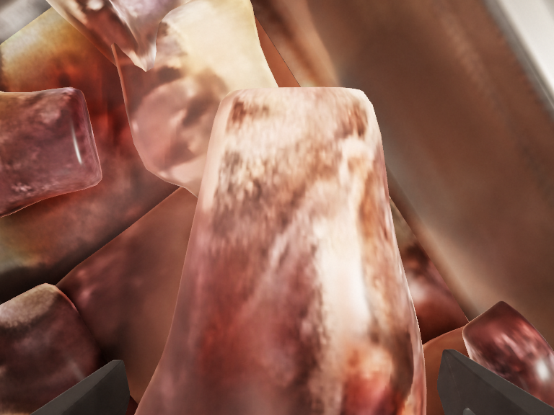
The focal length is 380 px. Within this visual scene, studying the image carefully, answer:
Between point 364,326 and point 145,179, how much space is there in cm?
17.5

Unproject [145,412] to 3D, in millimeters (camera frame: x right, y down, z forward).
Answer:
(-46, 71, 131)

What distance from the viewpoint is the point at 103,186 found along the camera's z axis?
0.239 metres

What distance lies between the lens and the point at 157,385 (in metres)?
0.129

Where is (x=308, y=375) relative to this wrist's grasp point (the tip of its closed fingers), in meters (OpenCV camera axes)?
(0.008, 0.003, 0.003)

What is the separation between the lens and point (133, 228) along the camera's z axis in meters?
0.217

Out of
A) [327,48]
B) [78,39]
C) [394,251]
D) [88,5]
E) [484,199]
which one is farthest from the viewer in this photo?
[78,39]

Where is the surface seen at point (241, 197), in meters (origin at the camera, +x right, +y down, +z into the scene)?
(-0.011, -0.003, 0.116)

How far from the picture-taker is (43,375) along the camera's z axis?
19.8 centimetres

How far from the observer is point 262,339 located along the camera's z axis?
111 millimetres

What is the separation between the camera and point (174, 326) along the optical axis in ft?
0.416

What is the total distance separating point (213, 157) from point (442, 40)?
3.07 inches

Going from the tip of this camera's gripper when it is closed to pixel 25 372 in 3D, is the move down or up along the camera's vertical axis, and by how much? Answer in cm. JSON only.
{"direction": "down", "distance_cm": 3.9}

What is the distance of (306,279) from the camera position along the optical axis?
4.36 inches

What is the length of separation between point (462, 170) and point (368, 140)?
0.169ft

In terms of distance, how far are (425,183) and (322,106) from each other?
0.301 ft

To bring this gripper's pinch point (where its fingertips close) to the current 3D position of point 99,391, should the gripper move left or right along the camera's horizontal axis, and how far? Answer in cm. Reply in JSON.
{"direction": "left", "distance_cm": 4.5}

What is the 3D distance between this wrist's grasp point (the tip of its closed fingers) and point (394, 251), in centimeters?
5.0

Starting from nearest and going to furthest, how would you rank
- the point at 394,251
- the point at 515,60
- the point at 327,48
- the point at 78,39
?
the point at 515,60, the point at 394,251, the point at 327,48, the point at 78,39

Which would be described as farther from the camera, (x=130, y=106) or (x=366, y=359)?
(x=130, y=106)

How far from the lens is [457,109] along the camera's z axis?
0.407 feet

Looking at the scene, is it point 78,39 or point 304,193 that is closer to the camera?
point 304,193

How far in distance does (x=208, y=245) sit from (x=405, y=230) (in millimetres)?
126

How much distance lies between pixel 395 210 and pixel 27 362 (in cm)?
21.1

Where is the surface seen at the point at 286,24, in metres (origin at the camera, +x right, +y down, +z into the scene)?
(0.005, -0.110, 0.226)

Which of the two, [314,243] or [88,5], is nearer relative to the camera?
[314,243]

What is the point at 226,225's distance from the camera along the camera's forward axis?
0.381 feet
